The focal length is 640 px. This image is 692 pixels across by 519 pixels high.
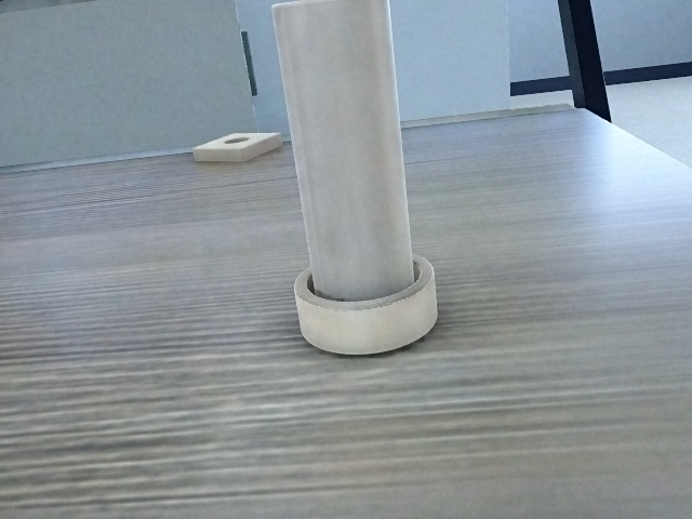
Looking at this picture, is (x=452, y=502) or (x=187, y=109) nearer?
(x=452, y=502)

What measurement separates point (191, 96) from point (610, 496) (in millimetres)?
1425

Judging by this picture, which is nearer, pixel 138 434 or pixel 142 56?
pixel 138 434

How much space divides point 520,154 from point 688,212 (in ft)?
0.400

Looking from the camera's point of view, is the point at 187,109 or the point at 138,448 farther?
the point at 187,109

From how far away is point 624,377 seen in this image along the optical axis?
151 mm

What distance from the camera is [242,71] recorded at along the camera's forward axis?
4.586ft

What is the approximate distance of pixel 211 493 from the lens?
13.2 centimetres

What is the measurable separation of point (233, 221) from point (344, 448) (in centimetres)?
18.2

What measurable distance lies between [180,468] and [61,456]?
0.032 m

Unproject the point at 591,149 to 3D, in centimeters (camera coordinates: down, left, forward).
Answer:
(-5.9, -13.1, 34.3)

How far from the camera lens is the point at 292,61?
0.157m

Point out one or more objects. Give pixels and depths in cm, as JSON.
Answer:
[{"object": "wooden ring", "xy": [420, 304], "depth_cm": 17.5}]

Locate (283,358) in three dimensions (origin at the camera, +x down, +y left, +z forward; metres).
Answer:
(0.028, 0.017, 0.179)

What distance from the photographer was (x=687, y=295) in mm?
184

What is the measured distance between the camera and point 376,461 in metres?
0.135

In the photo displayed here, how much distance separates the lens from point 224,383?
171 millimetres

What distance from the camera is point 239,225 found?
29.7 cm
